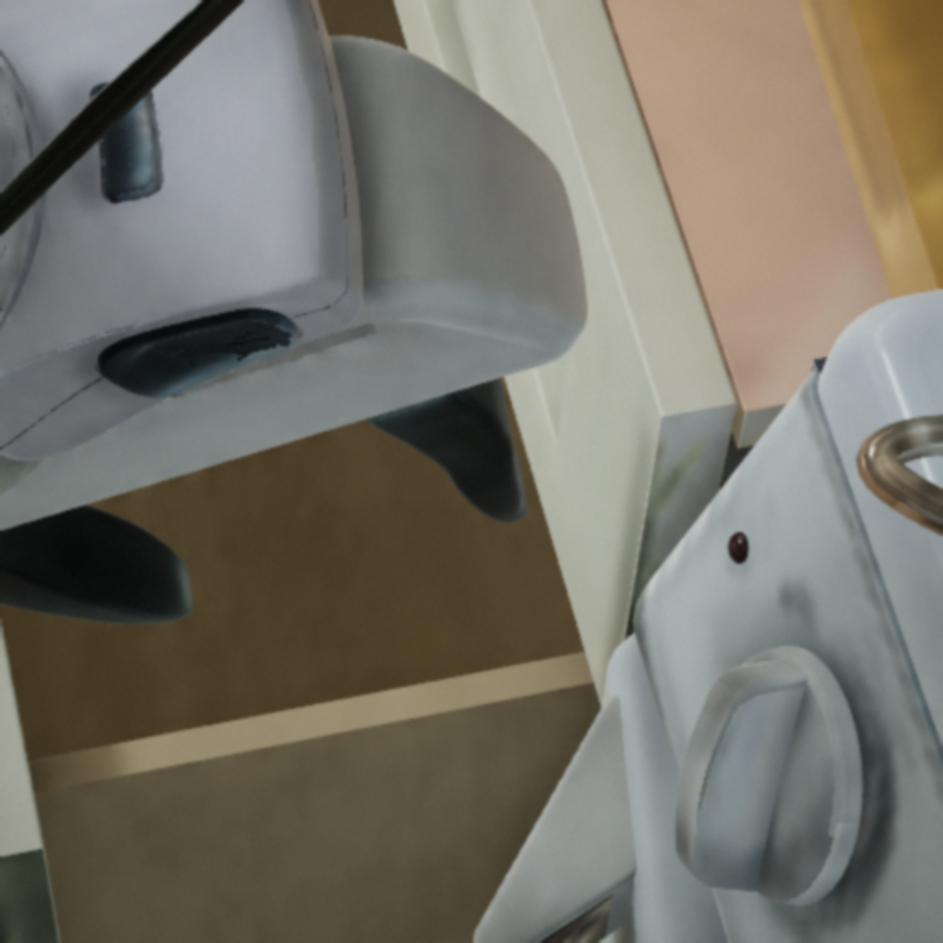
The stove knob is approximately 3.9 centimetres in width.
